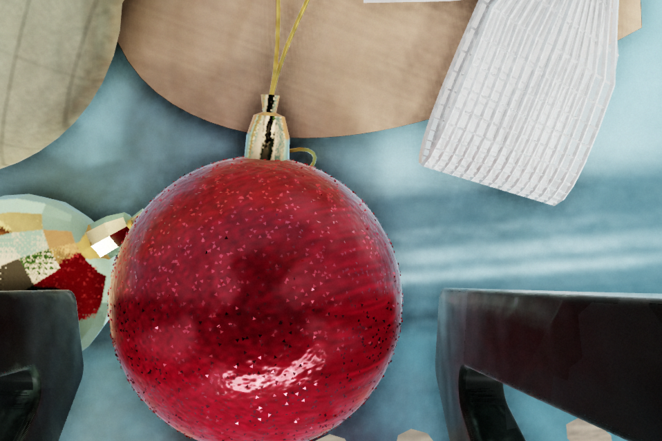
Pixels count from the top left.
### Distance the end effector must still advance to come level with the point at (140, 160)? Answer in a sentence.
It's 20mm.

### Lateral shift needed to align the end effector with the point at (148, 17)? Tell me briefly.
Roughly 17mm to the left for the point at (148, 17).

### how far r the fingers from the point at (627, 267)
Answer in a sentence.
That's about 73mm.

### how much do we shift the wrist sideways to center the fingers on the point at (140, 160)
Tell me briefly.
Close to 23mm to the left.

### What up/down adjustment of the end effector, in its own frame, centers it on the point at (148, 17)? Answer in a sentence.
You need 47mm up.

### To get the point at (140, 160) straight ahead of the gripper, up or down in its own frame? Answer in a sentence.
In gripper coordinates, the vertical direction toward the point at (140, 160) is up.

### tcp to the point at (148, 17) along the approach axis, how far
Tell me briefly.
11mm along the approach axis.

